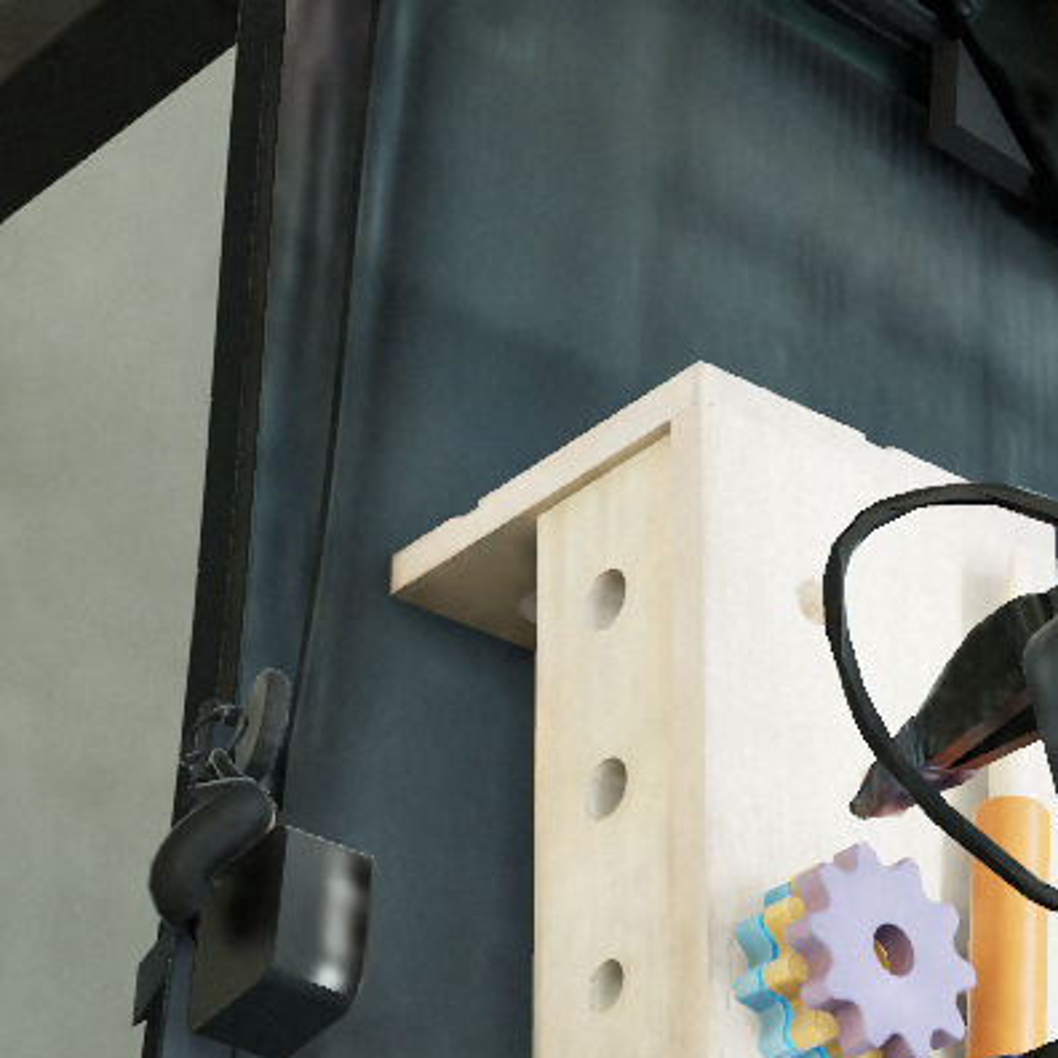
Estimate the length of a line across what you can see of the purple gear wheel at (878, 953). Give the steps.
Real span ≈ 5.3 cm
Edges: (826, 863), (933, 1049)
Apparent span = √((933 - 826)² + (1049 - 863)²) = 215 px
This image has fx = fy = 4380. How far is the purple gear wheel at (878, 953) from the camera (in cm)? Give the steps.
Depth = focal length · real span / apparent span = 4380 · 5.3 / 215 = 108.0 cm
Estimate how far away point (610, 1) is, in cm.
133.8
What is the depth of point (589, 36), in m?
1.325
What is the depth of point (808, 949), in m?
1.020
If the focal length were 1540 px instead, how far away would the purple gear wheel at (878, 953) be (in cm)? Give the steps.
Depth = focal length · real span / apparent span = 1540 · 5.3 / 215 = 38.0 cm
